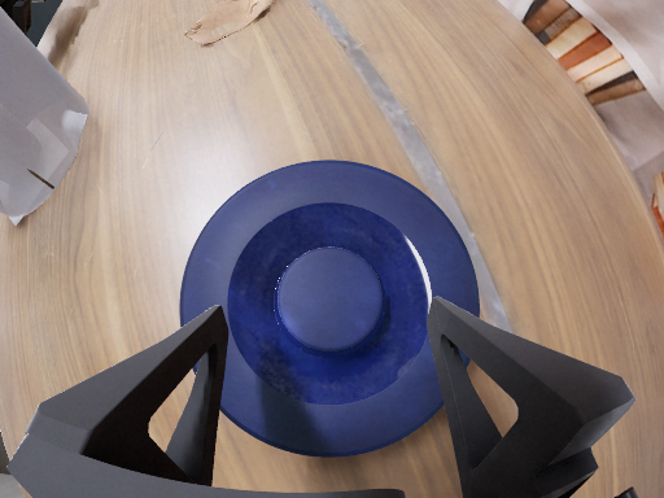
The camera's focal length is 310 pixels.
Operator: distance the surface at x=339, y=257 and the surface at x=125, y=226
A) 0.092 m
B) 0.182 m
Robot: B) 0.182 m
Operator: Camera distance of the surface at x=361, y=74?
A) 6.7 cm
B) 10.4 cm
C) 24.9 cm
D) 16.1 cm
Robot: C) 24.9 cm
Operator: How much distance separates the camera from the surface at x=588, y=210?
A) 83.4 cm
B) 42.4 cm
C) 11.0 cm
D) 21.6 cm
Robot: D) 21.6 cm
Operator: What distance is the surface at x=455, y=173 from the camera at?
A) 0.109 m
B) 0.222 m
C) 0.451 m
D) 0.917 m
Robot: B) 0.222 m
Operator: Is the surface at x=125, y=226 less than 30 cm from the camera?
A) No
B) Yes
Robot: B) Yes
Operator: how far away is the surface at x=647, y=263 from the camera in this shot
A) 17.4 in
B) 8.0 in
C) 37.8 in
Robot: B) 8.0 in
